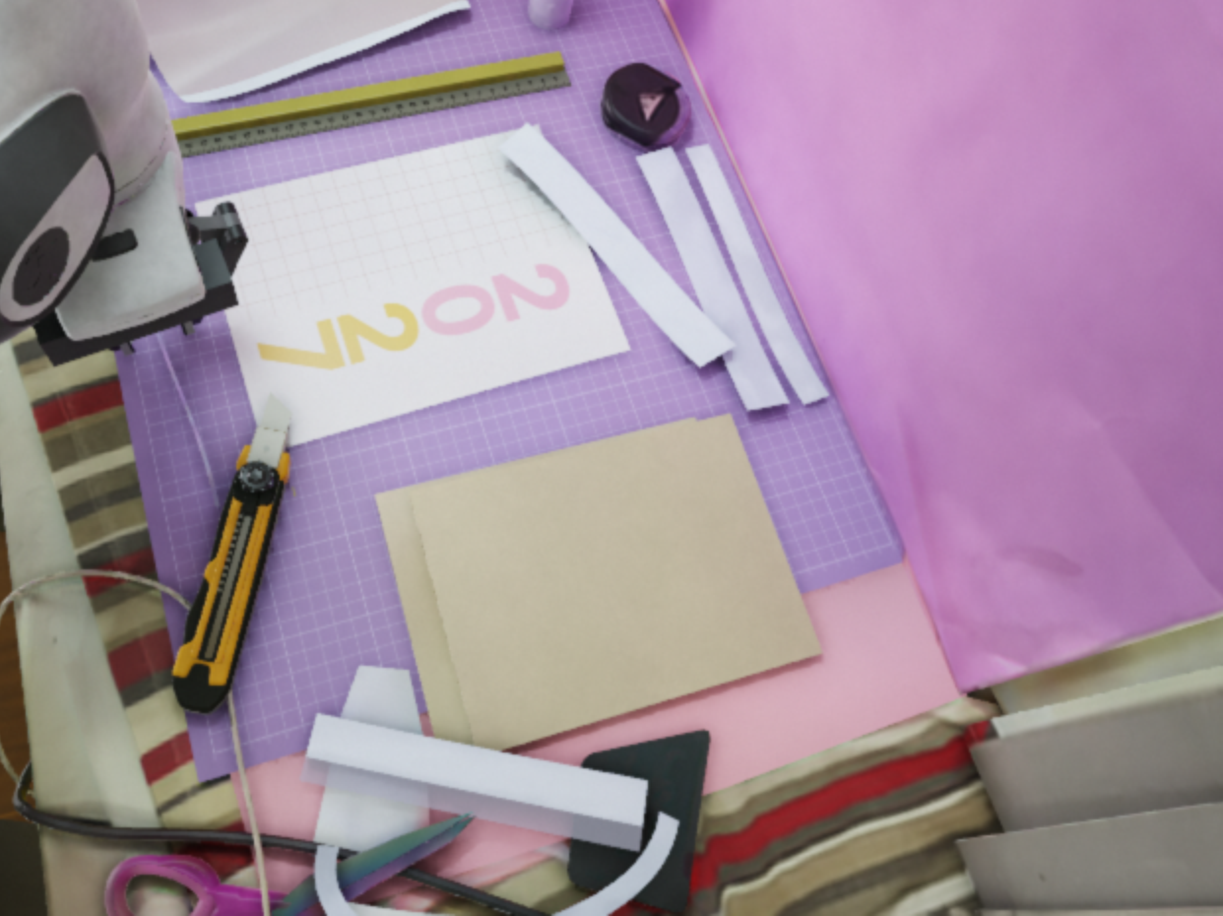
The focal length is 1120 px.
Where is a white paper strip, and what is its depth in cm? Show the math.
Position in the image: (806, 381)
Opposite edges: (692, 147), (814, 401)
Apparent span = sqrt((814 - 692)^2 + (401 - 147)^2) = 282 px
Physical span: about 20.9 cm
Depth = focal length * physical span / apparent span = 1120 * 20.9 / 282 = 83.0 cm
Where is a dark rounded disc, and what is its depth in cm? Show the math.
Position in the image: (658, 99)
Opposite edges: (603, 86), (684, 127)
Apparent span = sqrt((684 - 603)^2 + (127 - 86)^2) = 91 px
Physical span: about 6.7 cm
Depth = focal length * physical span / apparent span = 1120 * 6.7 / 91 = 82.5 cm
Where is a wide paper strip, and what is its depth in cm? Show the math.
Position in the image: (402, 753)
Opposite edges: (307, 747), (643, 816)
Apparent span = sqrt((643 - 307)^2 + (816 - 747)^2) = 343 px
Physical span: about 18.8 cm
Depth = focal length * physical span / apparent span = 1120 * 18.8 / 343 = 61.4 cm
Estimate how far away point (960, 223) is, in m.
0.60
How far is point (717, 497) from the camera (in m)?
0.71
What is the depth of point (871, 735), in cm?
66.9
